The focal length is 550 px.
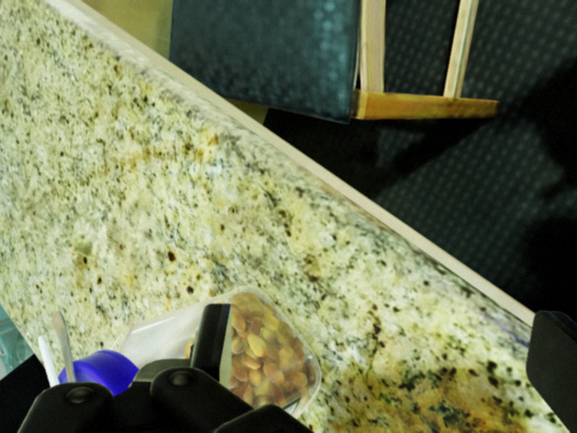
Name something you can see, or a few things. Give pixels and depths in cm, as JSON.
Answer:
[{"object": "white spoon", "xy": [48, 364], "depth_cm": 39.4}]

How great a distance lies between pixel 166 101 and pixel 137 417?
0.472 m

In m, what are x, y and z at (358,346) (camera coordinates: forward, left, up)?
(0.431, -0.055, -0.101)

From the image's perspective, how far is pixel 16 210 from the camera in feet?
2.613

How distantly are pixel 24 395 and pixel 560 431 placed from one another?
0.765 m

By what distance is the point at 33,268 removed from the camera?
2.584 ft

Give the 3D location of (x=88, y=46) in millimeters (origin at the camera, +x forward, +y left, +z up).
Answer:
(617, 227, 193)

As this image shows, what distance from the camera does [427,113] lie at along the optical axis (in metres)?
1.017

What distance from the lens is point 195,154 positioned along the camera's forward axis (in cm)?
52.4

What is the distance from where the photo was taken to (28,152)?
74.8cm

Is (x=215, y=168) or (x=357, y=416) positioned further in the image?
(x=215, y=168)

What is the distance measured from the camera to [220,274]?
525 mm

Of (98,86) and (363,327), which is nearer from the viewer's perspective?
(363,327)

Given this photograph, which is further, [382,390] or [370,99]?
[370,99]

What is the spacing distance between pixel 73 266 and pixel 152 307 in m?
0.169

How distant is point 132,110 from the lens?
22.84 inches

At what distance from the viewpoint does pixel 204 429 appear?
0.311 feet

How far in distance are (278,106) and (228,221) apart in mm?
460
